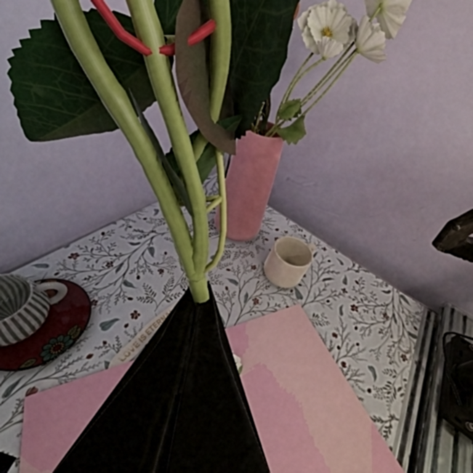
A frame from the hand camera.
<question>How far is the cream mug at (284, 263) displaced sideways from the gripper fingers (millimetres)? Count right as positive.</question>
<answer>+114</answer>
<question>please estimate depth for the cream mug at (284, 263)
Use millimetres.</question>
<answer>535</answer>
